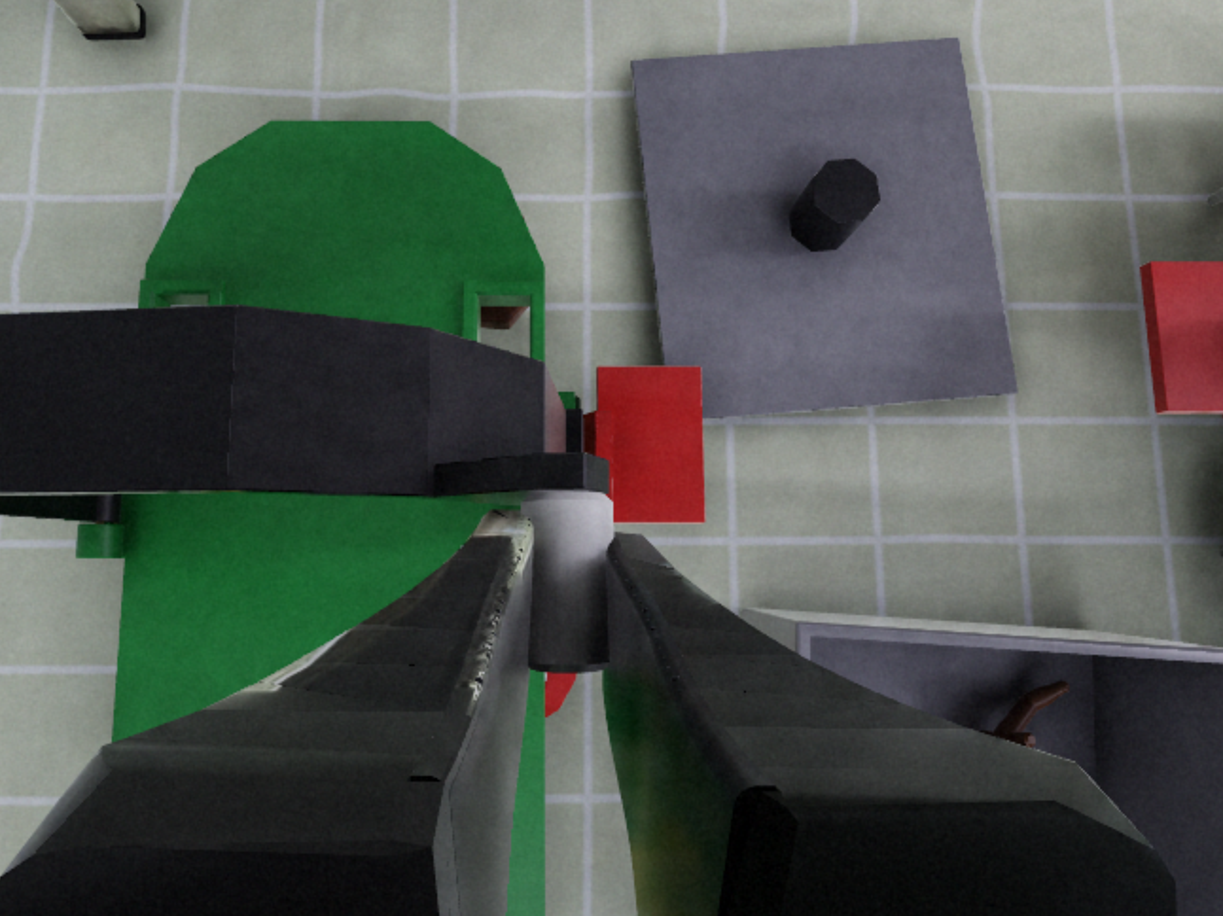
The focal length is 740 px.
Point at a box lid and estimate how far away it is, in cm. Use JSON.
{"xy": [746, 161], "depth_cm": 24.3}
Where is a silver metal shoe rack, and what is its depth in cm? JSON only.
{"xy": [84, 2], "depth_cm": 23.5}
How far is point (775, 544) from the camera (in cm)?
23.7
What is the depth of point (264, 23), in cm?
25.8
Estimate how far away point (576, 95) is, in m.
0.256
